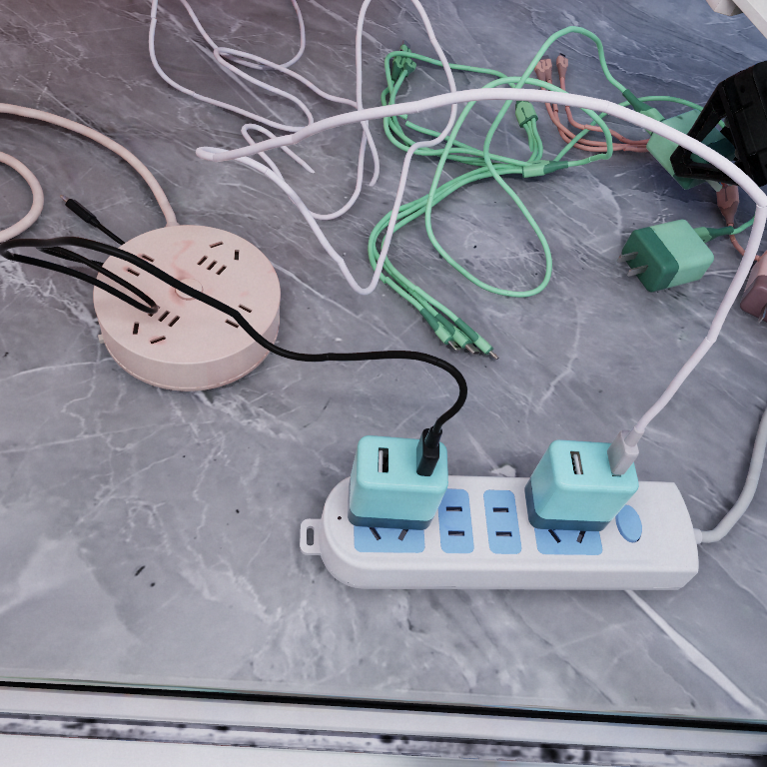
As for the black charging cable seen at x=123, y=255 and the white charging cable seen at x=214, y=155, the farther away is the white charging cable.
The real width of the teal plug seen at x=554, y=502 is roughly 5.1 centimeters.
